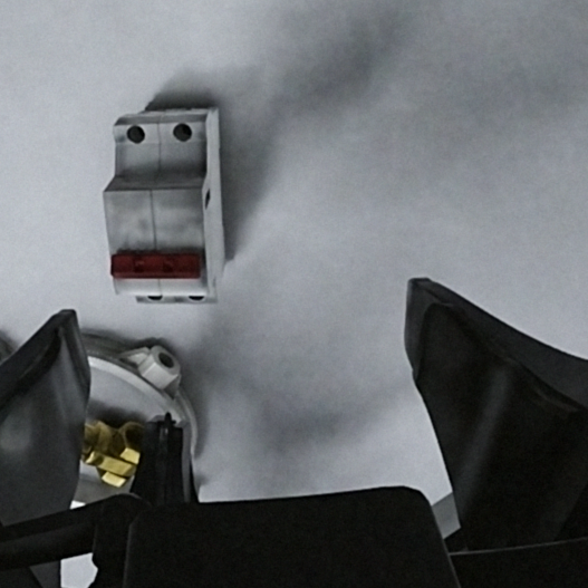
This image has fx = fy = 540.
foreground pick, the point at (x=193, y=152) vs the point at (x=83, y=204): the point at (x=193, y=152)
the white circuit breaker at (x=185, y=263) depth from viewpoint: 7 inches
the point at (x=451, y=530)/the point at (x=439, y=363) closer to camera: the point at (x=439, y=363)
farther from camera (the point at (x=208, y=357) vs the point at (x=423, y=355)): the point at (x=208, y=357)
